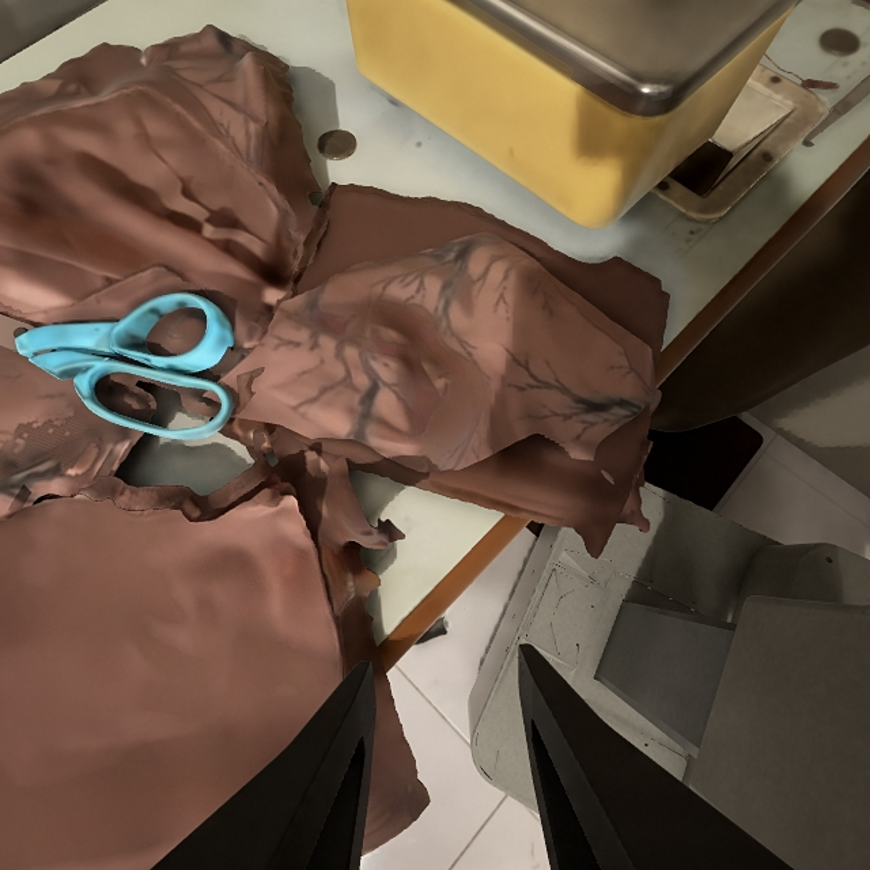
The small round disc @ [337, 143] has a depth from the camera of 28.5 centimeters.
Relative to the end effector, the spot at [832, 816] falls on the right.
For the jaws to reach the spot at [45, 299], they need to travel 19.8 centimeters to the left, 8.8 centimeters up and 14.2 centimeters forward.
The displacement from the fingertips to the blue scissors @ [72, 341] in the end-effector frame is 18.3 centimeters to the left, 6.8 centimeters up and 13.4 centimeters forward.
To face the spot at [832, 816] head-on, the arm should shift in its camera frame down.
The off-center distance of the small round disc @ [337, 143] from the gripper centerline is 6.8 centimeters to the left.
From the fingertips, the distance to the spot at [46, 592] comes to 19.5 centimeters.
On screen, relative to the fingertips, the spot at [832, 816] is lower.
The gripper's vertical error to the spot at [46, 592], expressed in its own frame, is 3.6 centimeters down.
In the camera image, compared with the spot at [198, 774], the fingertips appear higher.
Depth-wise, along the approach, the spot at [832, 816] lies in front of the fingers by 7.9 centimeters.
